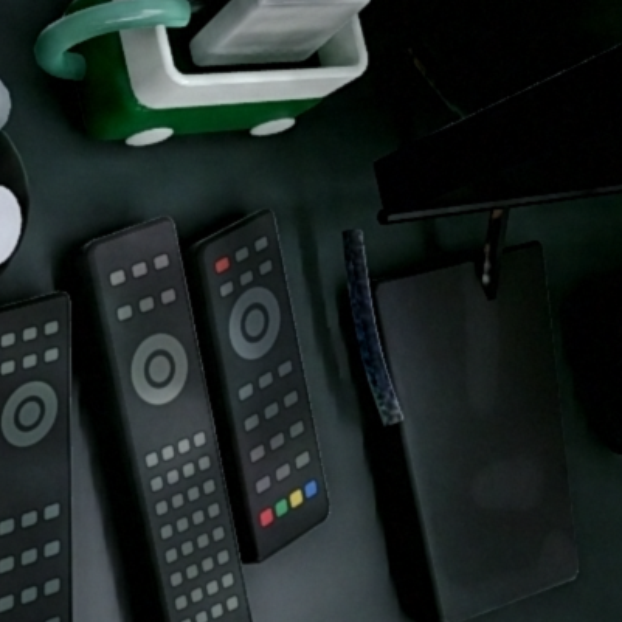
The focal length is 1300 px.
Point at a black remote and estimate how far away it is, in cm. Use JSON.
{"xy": [182, 611], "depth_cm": 56.1}
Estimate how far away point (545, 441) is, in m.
0.68
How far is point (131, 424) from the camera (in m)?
0.56
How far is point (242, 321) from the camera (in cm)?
60.4
